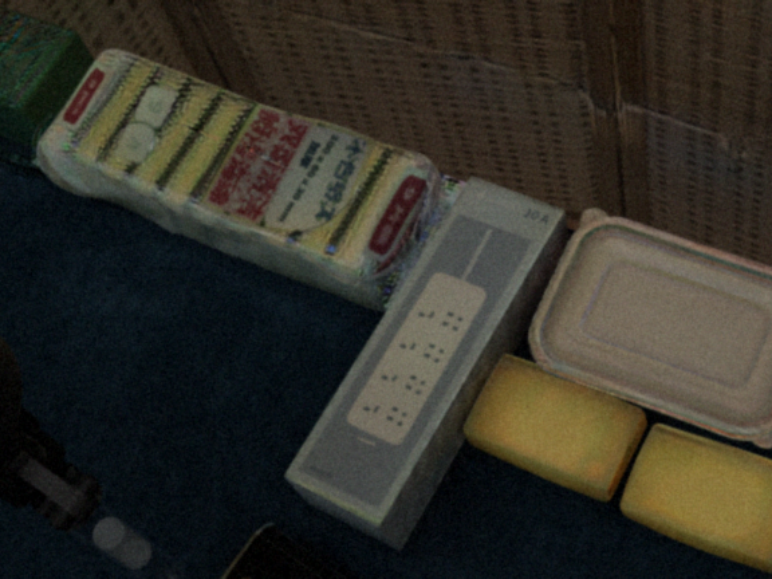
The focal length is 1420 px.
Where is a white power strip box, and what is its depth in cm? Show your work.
Position in the image: (421, 343)
Edges: (339, 518), (523, 195)
Size in the image = √((523 − 339)² + (518 − 195)²) = 372 px
Real size ≈ 26.5 cm
Distance = focal length × real size / size in the image = 1420 × 26.5 / 372 = 101.2 cm
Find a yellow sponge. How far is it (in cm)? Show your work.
Position in the image: (668, 475)
Edges: (697, 548), (733, 446)
Size in the image = √((733 − 697)² + (548 − 446)²) = 108 px
Real size ≈ 7.1 cm
Distance = focal length × real size / size in the image = 1420 × 7.1 / 108 = 93.4 cm
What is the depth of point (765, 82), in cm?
146.1
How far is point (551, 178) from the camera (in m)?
1.817
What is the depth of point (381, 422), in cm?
95.7
